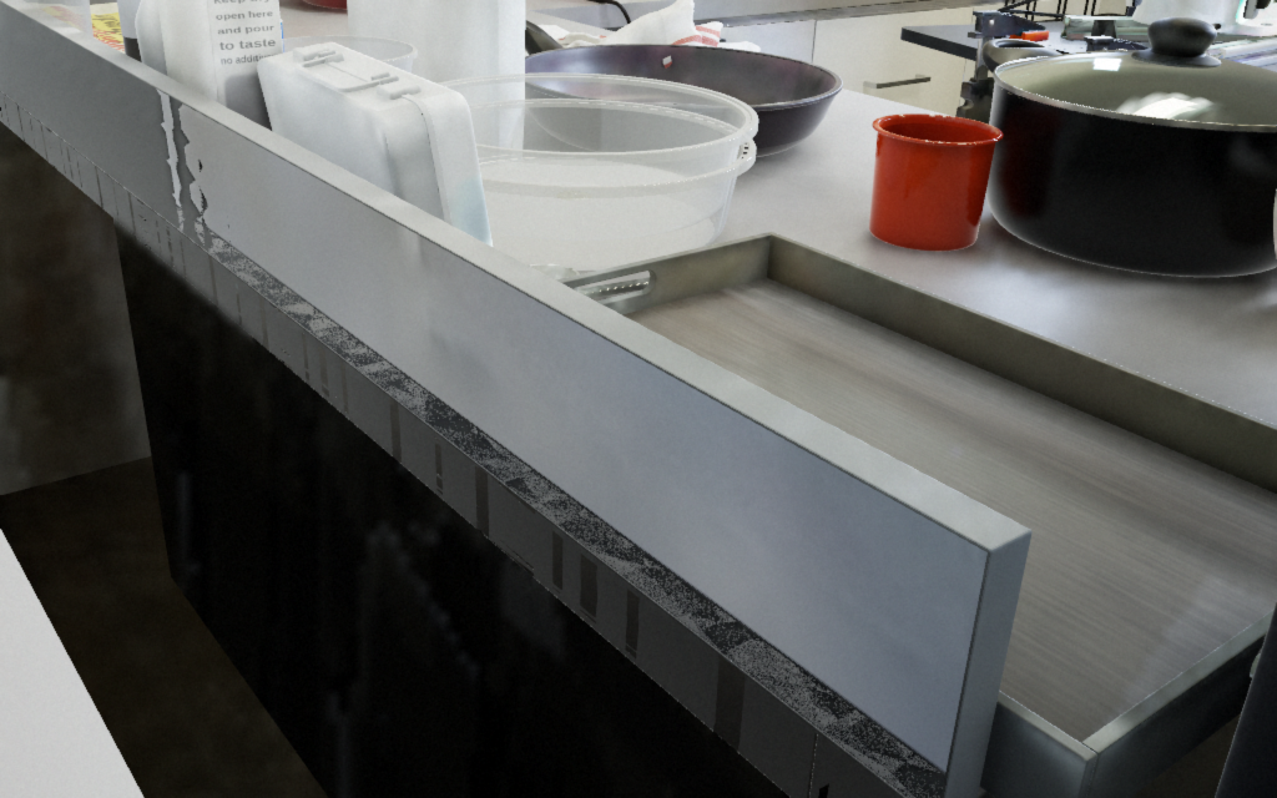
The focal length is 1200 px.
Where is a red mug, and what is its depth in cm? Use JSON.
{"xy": [930, 185], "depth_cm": 83.8}
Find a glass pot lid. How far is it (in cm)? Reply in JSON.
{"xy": [1180, 87], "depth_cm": 80.3}
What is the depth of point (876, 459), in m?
0.37
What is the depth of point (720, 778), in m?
0.74
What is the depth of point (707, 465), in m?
0.45
